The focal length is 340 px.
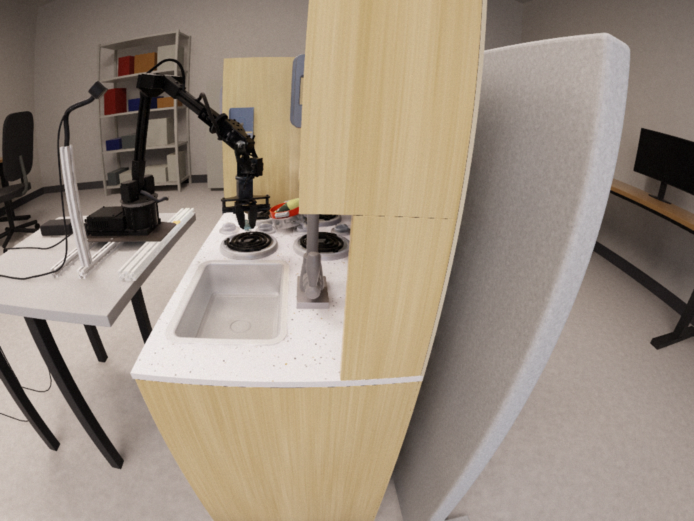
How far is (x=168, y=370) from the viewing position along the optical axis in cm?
38.2

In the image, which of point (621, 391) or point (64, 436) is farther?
point (621, 391)

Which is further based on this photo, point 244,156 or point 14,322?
point 14,322

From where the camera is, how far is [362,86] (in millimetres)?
258

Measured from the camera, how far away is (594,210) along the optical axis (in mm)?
248

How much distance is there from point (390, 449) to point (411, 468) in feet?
0.815

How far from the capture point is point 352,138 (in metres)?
0.278

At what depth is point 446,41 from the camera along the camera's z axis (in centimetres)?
24.5

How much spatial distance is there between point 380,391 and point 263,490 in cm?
34.2

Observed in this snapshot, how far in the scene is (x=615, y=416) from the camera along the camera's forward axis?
96.0cm

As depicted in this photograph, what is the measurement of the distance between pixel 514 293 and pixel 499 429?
7.41 inches

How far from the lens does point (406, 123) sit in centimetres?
27.6

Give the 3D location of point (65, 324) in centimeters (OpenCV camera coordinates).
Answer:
(-138.9, 31.6, 124.1)

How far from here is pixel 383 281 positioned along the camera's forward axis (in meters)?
0.344

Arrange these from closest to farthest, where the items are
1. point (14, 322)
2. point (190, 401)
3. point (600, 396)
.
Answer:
point (190, 401)
point (600, 396)
point (14, 322)

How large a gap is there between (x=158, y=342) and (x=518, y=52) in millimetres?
605

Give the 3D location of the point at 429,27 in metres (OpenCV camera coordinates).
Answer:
(0.071, -0.202, 0.239)
